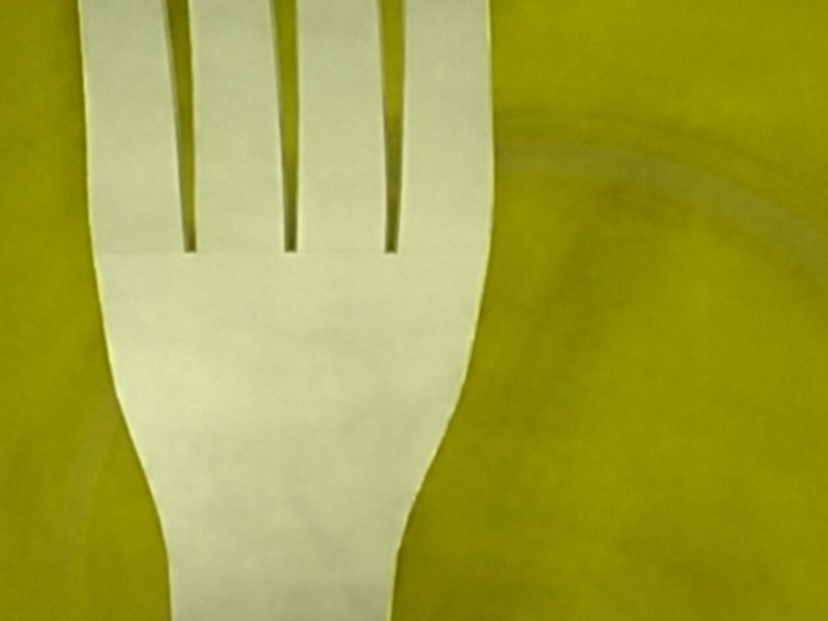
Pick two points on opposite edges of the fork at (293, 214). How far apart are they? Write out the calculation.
Real size ≈ 2.5 cm
Edge pixels: (89, 222), (492, 208)
Size in pixels = √((492 − 89)² + (222 − 208)²) = 403 px
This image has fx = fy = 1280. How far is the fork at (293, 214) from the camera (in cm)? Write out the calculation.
Depth = focal length × real size ÷ size in pixels = 1280 × 2.5 ÷ 403 = 7.9 cm
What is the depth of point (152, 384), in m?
0.078
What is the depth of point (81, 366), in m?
0.144
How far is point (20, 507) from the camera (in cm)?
14.5
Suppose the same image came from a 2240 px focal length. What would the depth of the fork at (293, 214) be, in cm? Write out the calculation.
Depth = focal length × real size ÷ size in pixels = 2240 × 2.5 ÷ 403 = 13.9 cm
